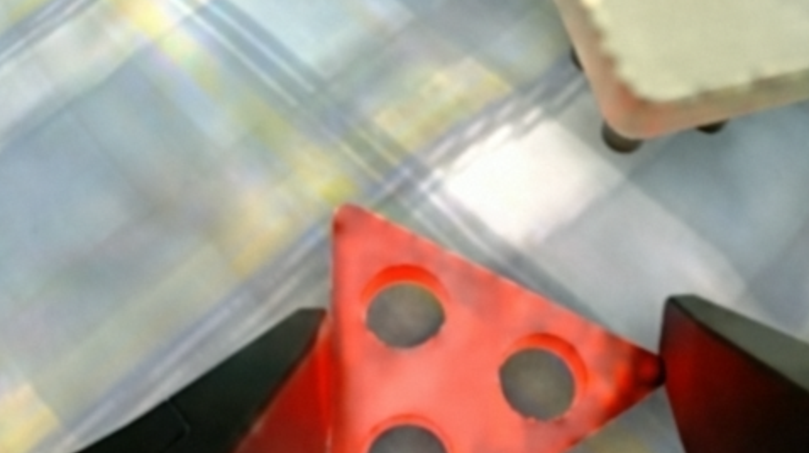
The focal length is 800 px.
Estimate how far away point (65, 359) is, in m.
0.141
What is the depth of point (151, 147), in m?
0.160
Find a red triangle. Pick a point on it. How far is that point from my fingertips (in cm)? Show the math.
Where the fingertips would meet: at (485, 339), depth: about 10.9 cm
Red triangle: at (478, 298), depth: about 11.0 cm
Ahead = object depth - fingertip depth = 11.0 - 10.9 = 0.1 cm
Right of the fingertips: about -0.1 cm
Down from the fingertips: about -0.6 cm
Total distance = sqrt(ahead^2 + right^2 + down^2) = sqrt(0.1^2 + (-0.1)^2 + (-0.6)^2) = 0.6 cm
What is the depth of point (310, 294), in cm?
14.4
